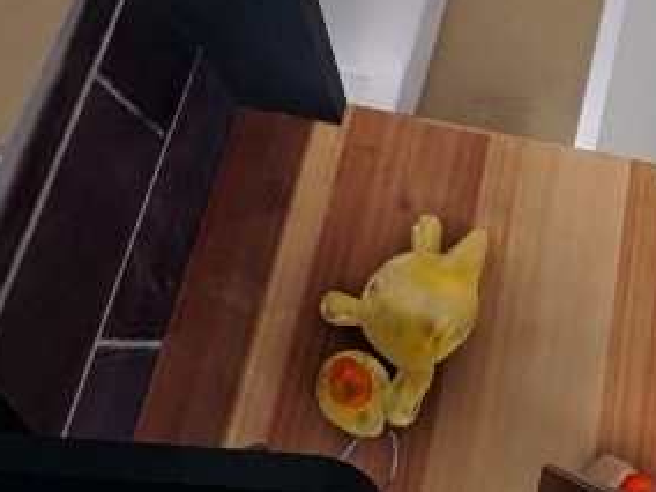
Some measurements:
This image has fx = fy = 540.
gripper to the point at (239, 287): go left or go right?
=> Left.
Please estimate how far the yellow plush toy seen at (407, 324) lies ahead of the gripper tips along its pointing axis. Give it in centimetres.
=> 4.0 centimetres.
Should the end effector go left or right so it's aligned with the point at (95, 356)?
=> Left.
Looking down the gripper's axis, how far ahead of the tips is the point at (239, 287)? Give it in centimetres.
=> 7.6 centimetres.
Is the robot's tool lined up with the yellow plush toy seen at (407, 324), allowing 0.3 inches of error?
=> No.
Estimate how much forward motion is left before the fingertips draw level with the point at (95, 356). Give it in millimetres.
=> 22 millimetres.
